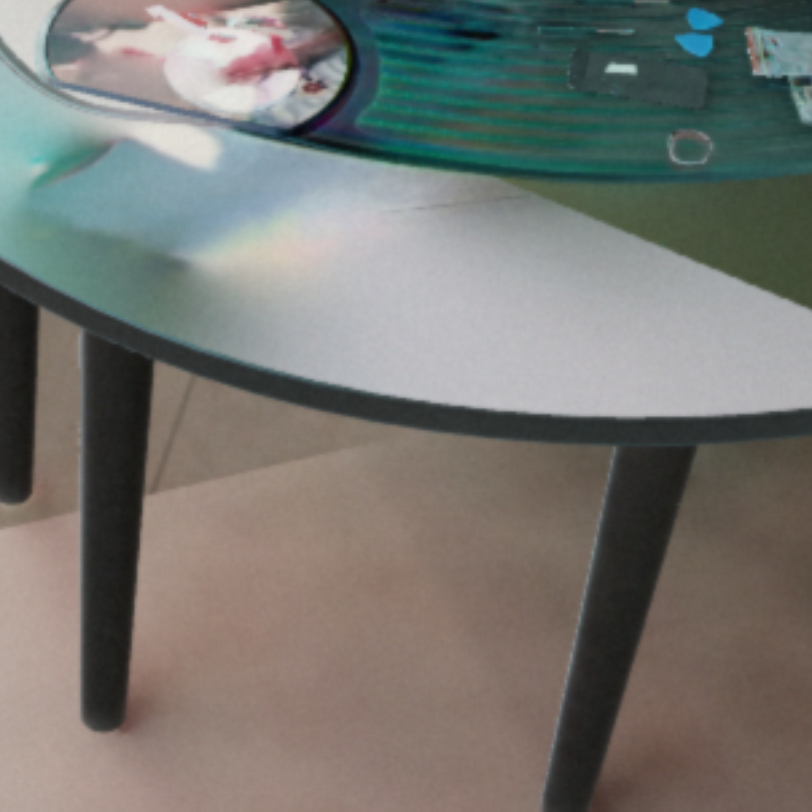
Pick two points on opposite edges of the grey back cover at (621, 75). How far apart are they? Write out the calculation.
Actual span ≈ 11.1 cm
Endpoints: (570, 67), (706, 89)
Apparent span = √((706 − 570)² + (89 − 67)²) = 138 px
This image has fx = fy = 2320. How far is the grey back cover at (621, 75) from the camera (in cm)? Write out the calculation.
Distance from the camera = focal length × actual span ÷ apparent span = 2320 × 11.1 ÷ 138 = 186.6 cm
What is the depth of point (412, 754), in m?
2.17
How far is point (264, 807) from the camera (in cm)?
211.6
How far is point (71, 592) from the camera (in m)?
2.30
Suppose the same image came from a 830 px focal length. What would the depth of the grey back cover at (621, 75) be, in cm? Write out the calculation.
Distance from the camera = focal length × actual span ÷ apparent span = 830 × 11.1 ÷ 138 = 66.8 cm
